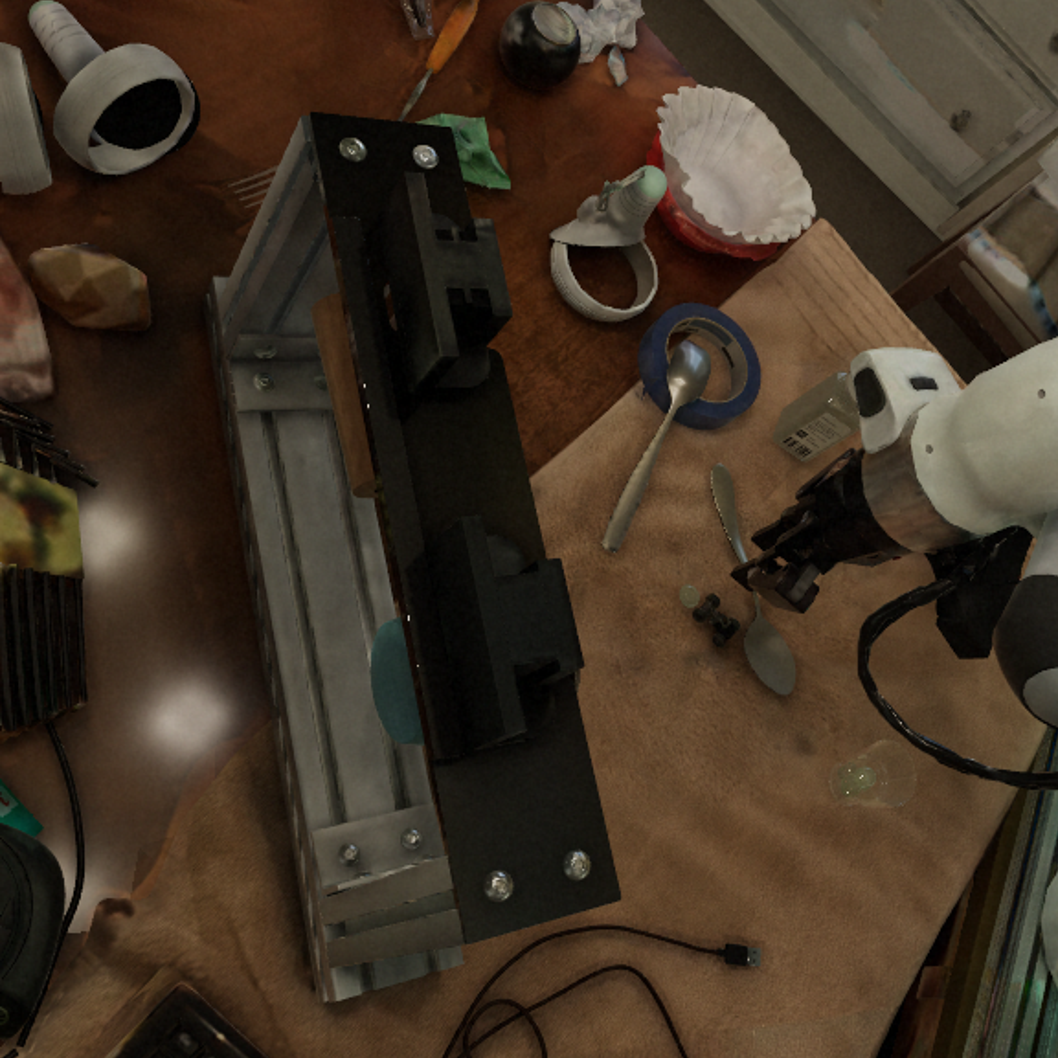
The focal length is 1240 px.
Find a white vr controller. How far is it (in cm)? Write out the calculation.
Location: (142, 120)
Endpoints: (72, 157), (125, 44)
Span in the image = √((125 − 72)² + (157 − 44)²) = 125 px
Actual span ≈ 8.1 cm
Distance from the camera = focal length × actual span ÷ span in the image = 1240 × 8.1 ÷ 125 = 80.4 cm
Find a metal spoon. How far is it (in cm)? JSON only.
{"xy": [763, 643], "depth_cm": 100.5}
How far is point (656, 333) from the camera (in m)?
1.02
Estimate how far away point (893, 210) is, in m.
2.50
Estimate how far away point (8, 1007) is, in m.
0.64
